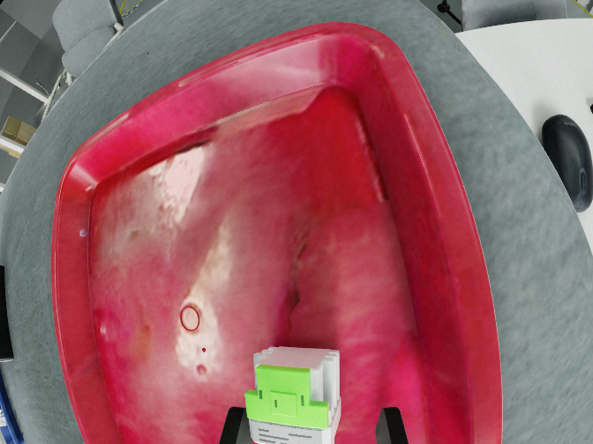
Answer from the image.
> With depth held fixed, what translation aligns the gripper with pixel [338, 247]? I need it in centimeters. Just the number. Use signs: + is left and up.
-1.0, 5.6
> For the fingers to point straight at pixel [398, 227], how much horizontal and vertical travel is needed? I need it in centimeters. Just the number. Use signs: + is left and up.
-3.4, 6.6
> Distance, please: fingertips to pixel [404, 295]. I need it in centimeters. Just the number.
6.2
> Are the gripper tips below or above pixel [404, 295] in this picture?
below
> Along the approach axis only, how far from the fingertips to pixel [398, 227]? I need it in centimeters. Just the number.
4.0
